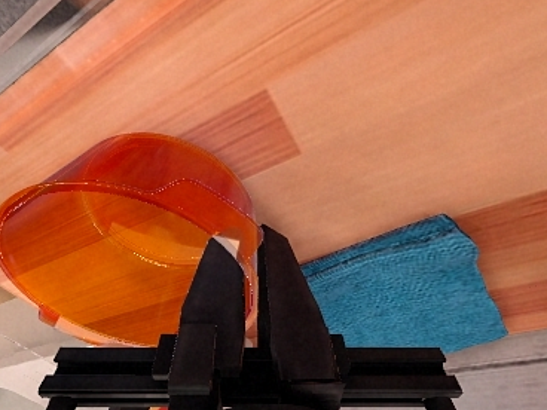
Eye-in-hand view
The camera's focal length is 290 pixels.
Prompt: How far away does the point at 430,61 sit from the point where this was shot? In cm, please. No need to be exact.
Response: 10 centimetres.

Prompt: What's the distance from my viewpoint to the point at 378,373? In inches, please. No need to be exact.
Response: 3 inches.

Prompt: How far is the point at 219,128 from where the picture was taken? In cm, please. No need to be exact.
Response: 11 centimetres.

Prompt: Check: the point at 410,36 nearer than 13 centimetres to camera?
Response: Yes.

